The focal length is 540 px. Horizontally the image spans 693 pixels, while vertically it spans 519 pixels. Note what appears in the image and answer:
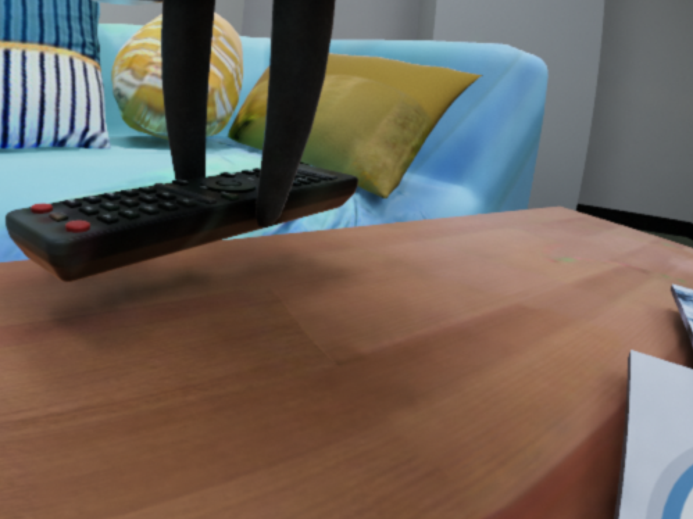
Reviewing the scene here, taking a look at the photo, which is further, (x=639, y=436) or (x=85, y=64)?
(x=85, y=64)

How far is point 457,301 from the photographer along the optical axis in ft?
0.857

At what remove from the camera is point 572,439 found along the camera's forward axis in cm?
15.6

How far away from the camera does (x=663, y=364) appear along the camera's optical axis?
186mm

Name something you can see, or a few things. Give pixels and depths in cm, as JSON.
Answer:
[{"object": "black remote control", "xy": [97, 221], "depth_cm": 16.3}]

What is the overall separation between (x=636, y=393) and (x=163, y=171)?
0.602m

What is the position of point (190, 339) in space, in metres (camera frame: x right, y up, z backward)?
(-0.056, -0.029, -0.187)

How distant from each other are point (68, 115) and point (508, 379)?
2.420ft

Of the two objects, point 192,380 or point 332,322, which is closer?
point 192,380

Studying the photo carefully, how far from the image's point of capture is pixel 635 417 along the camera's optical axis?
0.148 metres

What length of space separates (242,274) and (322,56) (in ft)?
0.380

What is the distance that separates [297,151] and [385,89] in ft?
1.861

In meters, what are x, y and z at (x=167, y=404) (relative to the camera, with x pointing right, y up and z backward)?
(-0.051, -0.043, -0.146)

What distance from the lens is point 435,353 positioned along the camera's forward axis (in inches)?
8.06

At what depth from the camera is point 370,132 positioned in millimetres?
702

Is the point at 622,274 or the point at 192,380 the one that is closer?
the point at 192,380

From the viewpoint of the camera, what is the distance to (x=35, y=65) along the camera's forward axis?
65.2cm

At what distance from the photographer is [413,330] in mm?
222
